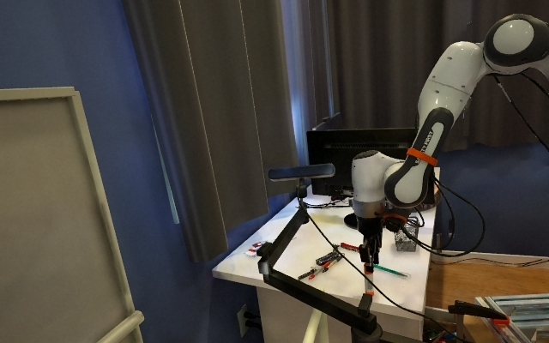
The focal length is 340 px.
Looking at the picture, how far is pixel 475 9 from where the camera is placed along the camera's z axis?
1949mm

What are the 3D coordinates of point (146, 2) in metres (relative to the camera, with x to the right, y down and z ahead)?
(-0.332, -0.438, 0.868)

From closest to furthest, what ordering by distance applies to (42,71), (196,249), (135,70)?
1. (42,71)
2. (135,70)
3. (196,249)

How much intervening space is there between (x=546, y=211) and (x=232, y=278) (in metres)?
2.120

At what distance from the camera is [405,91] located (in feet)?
7.153

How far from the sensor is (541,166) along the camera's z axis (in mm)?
2106

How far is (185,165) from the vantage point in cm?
100.8

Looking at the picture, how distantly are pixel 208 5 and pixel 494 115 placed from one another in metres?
1.807

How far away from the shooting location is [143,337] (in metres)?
1.018

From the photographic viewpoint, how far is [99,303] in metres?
0.632

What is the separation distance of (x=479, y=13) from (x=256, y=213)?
1.748 m

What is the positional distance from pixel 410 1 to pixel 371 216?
1697 mm

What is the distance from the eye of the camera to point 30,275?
1.698 feet

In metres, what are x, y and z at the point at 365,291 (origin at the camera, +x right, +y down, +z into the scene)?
(0.283, 0.374, 1.041)

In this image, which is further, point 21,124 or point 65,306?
point 65,306

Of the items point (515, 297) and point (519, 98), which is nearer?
point (515, 297)

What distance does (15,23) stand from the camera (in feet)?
2.310

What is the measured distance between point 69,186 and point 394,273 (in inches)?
39.40

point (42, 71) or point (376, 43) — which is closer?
point (42, 71)

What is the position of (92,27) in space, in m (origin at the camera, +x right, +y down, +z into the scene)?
(-0.465, -0.367, 0.857)

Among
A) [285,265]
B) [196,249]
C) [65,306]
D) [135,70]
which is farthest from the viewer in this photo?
[285,265]

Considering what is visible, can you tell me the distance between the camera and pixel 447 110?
2.598 ft

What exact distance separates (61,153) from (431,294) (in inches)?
87.86
